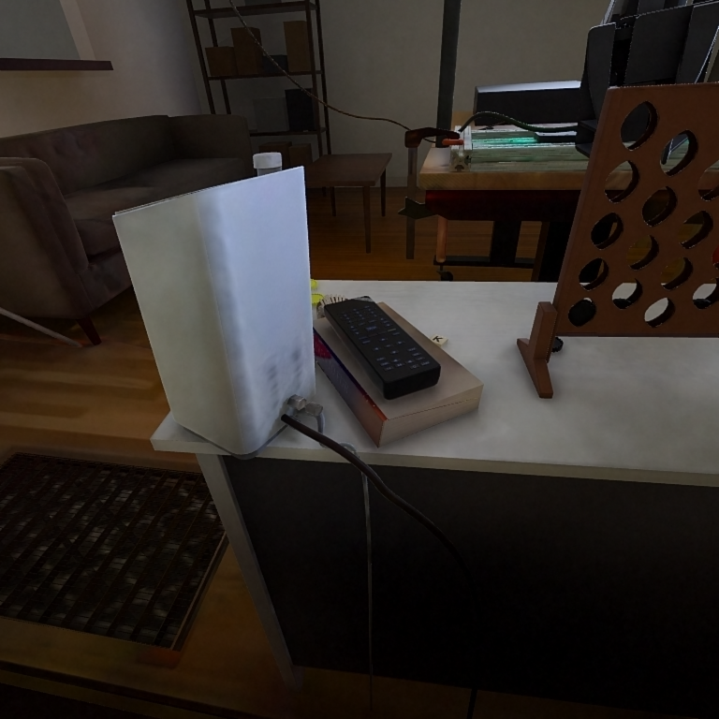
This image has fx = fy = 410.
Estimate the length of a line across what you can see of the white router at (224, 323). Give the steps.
Actual size ~ 12.9 cm
Opposite edges: (149, 343), (311, 302)
Size in the image = sqrt((311 - 149)**2 + (343 - 302)**2) = 167 px
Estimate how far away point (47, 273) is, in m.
1.51
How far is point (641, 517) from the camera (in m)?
0.36
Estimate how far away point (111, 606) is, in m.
0.88
